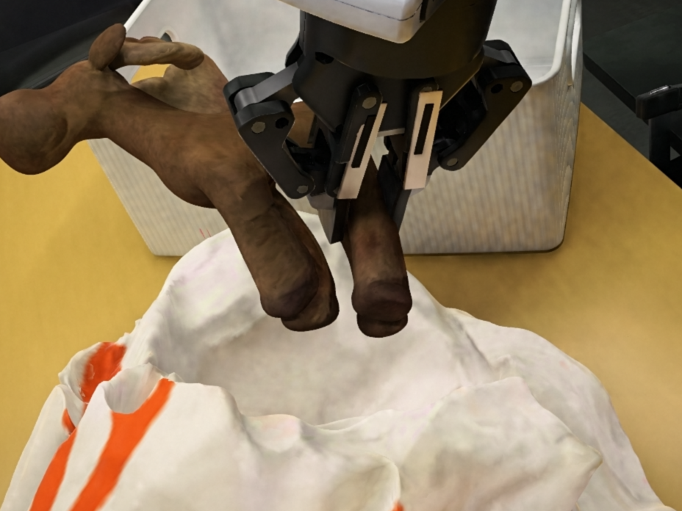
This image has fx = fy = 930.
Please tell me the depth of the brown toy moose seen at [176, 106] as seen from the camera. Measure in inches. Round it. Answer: 19
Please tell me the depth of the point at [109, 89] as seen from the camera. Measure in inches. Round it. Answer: 18
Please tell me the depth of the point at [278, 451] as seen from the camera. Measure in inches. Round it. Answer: 14
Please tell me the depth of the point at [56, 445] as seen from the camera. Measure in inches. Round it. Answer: 17
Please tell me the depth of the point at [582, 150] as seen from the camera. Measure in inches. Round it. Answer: 31
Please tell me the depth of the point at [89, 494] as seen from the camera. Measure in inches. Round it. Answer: 15
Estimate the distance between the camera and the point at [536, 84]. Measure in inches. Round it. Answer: 24
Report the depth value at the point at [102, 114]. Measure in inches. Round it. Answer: 18
